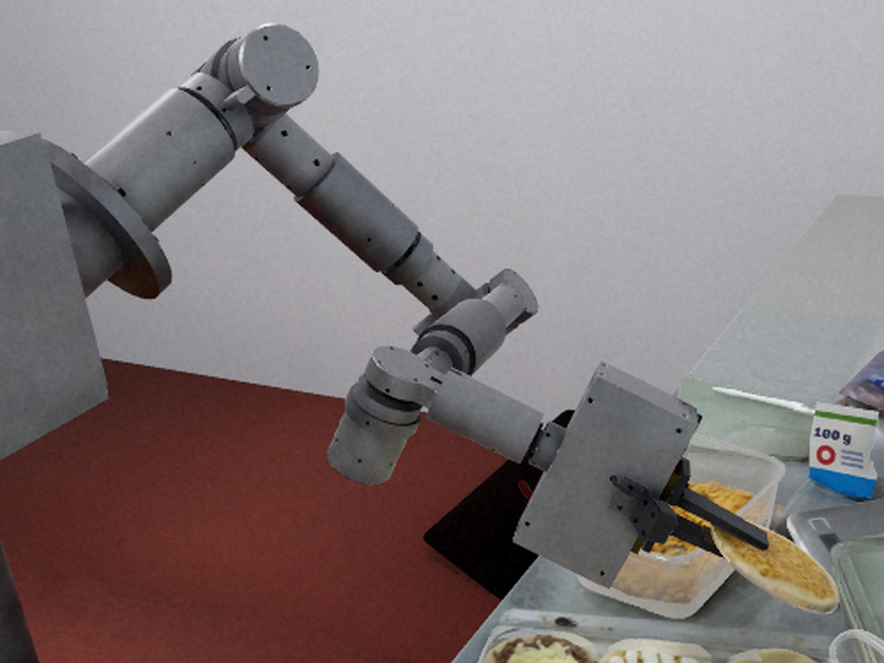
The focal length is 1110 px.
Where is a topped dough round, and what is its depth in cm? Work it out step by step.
Pixel: (792, 577)
Edges: (726, 532), (837, 606)
Apparent span = √((837 - 726)² + (606 - 532)²) = 133 px
Real span ≈ 9.6 cm
Depth = focal length · real span / apparent span = 1110 · 9.6 / 133 = 80.1 cm
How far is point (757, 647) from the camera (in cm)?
99.6
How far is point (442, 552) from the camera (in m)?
2.69
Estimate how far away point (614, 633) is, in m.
1.03
